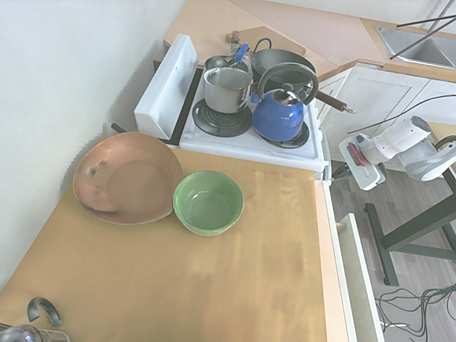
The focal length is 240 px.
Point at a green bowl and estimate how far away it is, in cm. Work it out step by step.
Pixel: (217, 201)
Edge pixels: (182, 223), (233, 179)
Apparent size = sqrt((233 - 182)^2 + (223 - 179)^2) = 67 px
Physical size ≈ 16.2 cm
Depth = focal length * physical size / apparent size = 240 * 16.2 / 67 = 58.0 cm
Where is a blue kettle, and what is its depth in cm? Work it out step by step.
Pixel: (273, 114)
Edge pixels: (262, 136), (296, 63)
Apparent size = sqrt((296 - 262)^2 + (136 - 63)^2) = 81 px
Physical size ≈ 21.7 cm
Depth = focal length * physical size / apparent size = 240 * 21.7 / 81 = 64.3 cm
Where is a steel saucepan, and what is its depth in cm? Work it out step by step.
Pixel: (221, 86)
Edge pixels: (204, 79), (251, 76)
Apparent size = sqrt((251 - 204)^2 + (79 - 76)^2) = 47 px
Physical size ≈ 15.3 cm
Depth = focal length * physical size / apparent size = 240 * 15.3 / 47 = 78.1 cm
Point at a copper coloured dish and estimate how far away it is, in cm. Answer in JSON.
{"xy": [122, 166], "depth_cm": 65.4}
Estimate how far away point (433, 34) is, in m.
1.60
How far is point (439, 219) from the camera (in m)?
1.16
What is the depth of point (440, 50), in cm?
148.0
